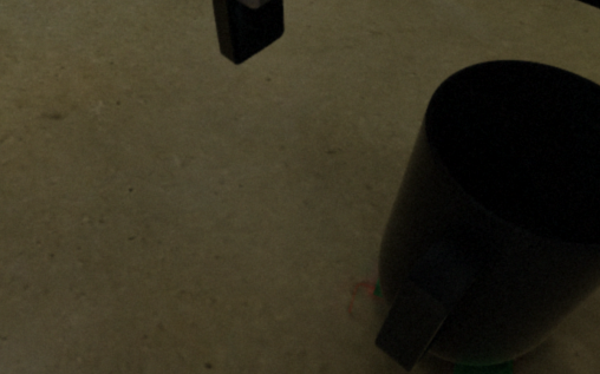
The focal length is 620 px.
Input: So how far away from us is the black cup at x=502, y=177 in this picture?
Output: I'd say 275 mm.
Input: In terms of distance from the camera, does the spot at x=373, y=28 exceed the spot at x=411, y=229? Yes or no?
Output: yes
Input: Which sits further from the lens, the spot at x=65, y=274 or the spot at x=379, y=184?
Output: The spot at x=379, y=184, by depth.
